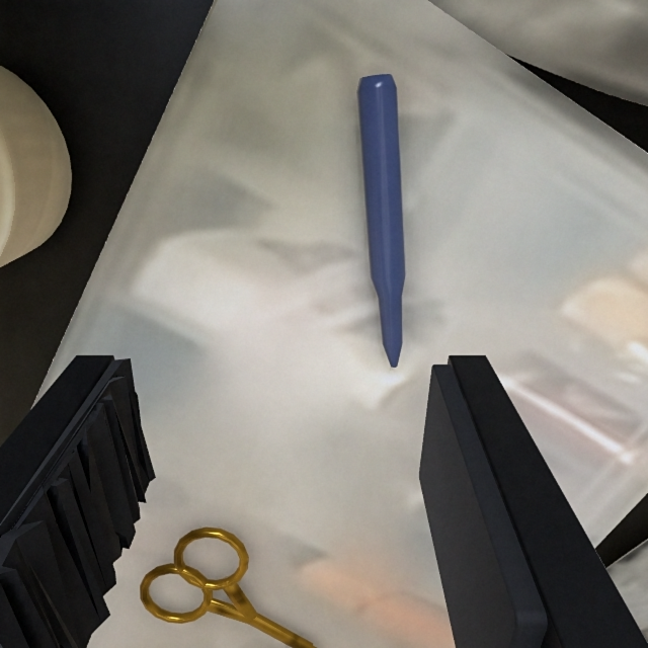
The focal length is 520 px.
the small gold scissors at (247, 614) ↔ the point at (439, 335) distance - 12.2 cm
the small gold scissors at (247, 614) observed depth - 18.5 cm
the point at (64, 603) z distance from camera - 6.7 cm
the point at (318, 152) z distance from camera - 13.7 cm
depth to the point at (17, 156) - 14.3 cm
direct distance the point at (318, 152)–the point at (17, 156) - 8.3 cm
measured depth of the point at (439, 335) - 15.3 cm
